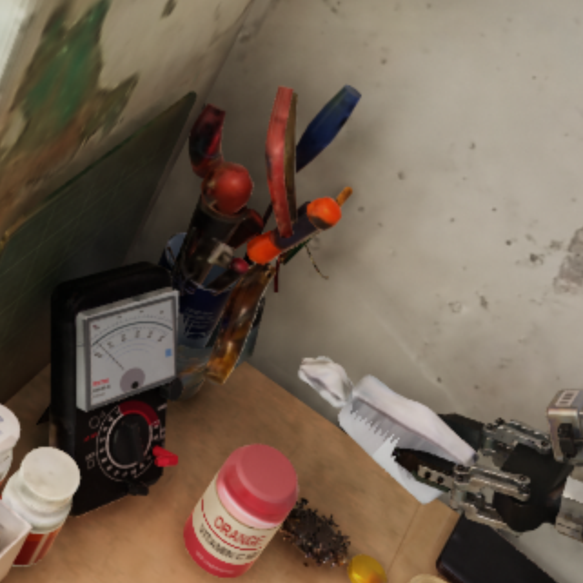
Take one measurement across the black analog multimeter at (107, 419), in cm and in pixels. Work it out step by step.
Actual size ≈ 18.7 cm
Endpoints: (98, 508), (125, 265)
Size in pixels = √((125 − 98)² + (508 − 265)²) = 244 px
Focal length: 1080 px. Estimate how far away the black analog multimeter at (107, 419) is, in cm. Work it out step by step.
Distance from the camera = focal length × actual size / size in pixels = 1080 × 18.7 / 244 = 82.8 cm
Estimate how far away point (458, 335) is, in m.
0.966
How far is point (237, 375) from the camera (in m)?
1.031
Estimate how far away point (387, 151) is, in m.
0.933
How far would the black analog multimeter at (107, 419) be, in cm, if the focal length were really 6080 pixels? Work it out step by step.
Distance from the camera = focal length × actual size / size in pixels = 6080 × 18.7 / 244 = 466.0 cm
